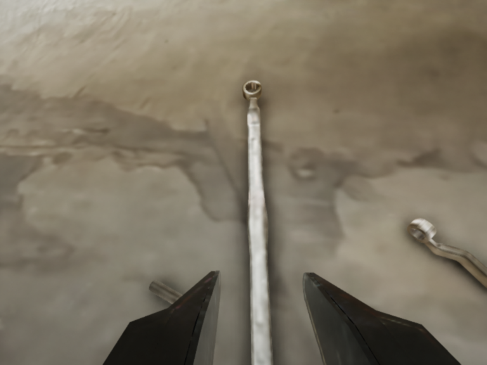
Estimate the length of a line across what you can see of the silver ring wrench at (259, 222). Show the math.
Physical size ≈ 1.1 cm
Edge pixels: (246, 222), (268, 222)
Apparent size = 268 - 246 = 22 px
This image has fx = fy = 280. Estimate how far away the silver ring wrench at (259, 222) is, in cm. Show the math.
Depth = focal length × physical size / apparent size = 280 × 1.1 / 22 = 14.0 cm
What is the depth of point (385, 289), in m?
0.131
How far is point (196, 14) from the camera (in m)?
0.247
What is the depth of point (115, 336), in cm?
13.0
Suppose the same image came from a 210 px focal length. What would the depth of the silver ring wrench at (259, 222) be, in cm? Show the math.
Depth = focal length × physical size / apparent size = 210 × 1.1 / 22 = 10.5 cm
